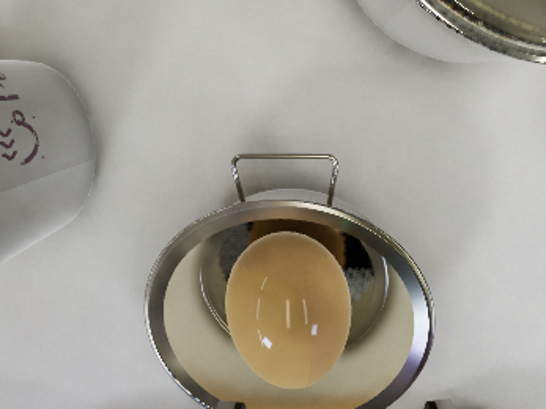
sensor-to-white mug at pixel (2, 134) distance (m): 0.101
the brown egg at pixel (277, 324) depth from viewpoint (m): 0.116
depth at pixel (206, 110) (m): 0.147
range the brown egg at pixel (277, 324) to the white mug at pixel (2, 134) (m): 0.103
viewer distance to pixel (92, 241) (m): 0.171
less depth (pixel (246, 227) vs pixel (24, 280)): pixel (246, 227)
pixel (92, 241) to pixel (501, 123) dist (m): 0.186
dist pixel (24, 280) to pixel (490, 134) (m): 0.241
